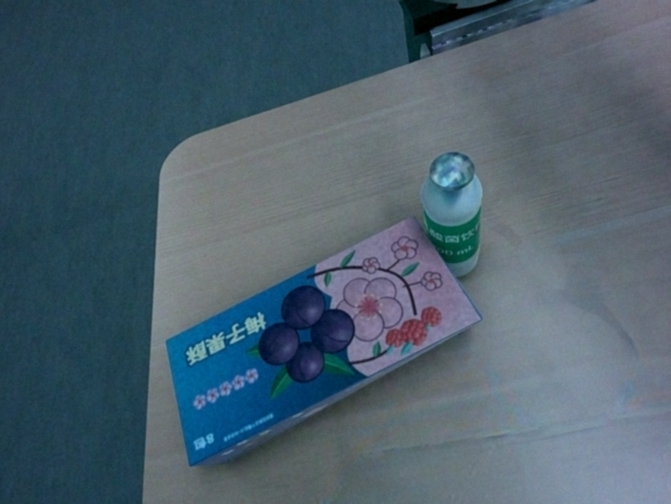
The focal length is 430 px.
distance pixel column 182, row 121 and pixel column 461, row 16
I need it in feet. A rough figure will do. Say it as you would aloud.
Five feet.
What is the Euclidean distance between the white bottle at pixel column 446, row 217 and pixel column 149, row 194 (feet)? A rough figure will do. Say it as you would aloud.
Five feet.
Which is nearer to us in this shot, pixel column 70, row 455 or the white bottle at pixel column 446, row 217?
The white bottle at pixel column 446, row 217.
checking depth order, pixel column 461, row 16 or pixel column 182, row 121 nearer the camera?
Pixel column 461, row 16.
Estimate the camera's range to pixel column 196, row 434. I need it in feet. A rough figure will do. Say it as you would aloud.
One foot.
